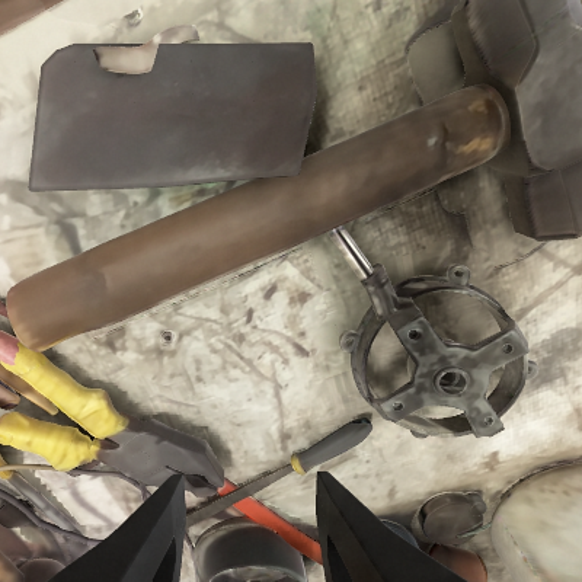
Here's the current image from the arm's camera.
**Question:** Does reaching the dark grey sheet at column 85, row 108 mean moving the hand left or right?
Options: left | right
**Answer:** left

**Question:** Give me the in-plane correction for aiming the gripper at the hammer at column 544, row 121.
Options: right 11.3 centimetres, down 10.3 centimetres | left 11.3 centimetres, down 10.3 centimetres | right 11.3 centimetres, up 10.3 centimetres | left 11.3 centimetres, up 10.3 centimetres
**Answer:** right 11.3 centimetres, up 10.3 centimetres

**Question:** Work out where to send the fingers, relative to themselves, to reach point column 230, row 536.
Options: left 1.1 centimetres, up 15.1 centimetres, forward 13.0 centimetres | left 1.1 centimetres, down 15.1 centimetres, forward 13.0 centimetres
**Answer:** left 1.1 centimetres, down 15.1 centimetres, forward 13.0 centimetres

**Question:** how far left-right is the metal file at column 355, row 427 relative to the hand
Options: left 6.6 centimetres | right 6.6 centimetres
**Answer:** right 6.6 centimetres

**Question:** Is the robot's tool lined up with point column 149, row 424, allowing 5 centimetres of error?
Options: No | Yes
**Answer:** No

